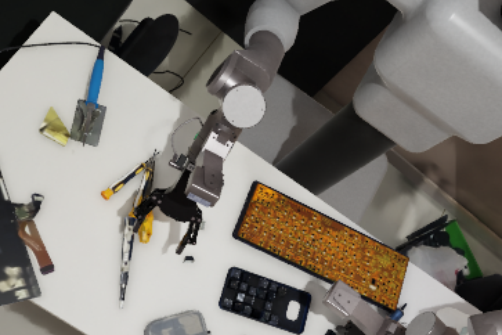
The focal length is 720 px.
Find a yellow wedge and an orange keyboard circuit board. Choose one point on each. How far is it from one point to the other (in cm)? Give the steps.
Yellow wedge: pixel (56, 133), depth ~ 125.7 cm
Orange keyboard circuit board: pixel (385, 270), depth ~ 141.4 cm
Offset in the image plane ~ 65.4 cm
Depth offset = 141.4 - 125.7 = 15.7 cm
Straight-line distance = sqrt(offset in the image plane**2 + depth offset**2) = sqrt(65.4**2 + 15.7**2) = 67.3 cm
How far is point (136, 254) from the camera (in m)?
1.26
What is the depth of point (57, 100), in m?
1.28
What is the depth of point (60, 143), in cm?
125.7
